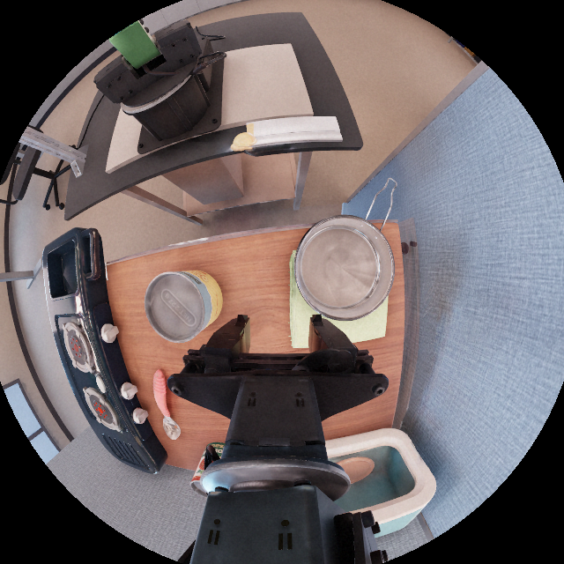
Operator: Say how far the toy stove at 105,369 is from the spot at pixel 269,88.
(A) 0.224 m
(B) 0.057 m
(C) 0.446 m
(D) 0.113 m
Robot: C
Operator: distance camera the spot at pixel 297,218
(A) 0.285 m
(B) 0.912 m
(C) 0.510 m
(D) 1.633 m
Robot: B
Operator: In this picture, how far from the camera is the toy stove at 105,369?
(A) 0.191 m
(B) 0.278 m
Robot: A
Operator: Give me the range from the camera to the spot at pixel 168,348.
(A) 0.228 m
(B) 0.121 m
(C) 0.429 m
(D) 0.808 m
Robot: A
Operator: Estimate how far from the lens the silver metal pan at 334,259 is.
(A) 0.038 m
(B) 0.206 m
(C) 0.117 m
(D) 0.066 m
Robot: B
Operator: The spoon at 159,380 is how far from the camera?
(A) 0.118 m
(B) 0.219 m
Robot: B
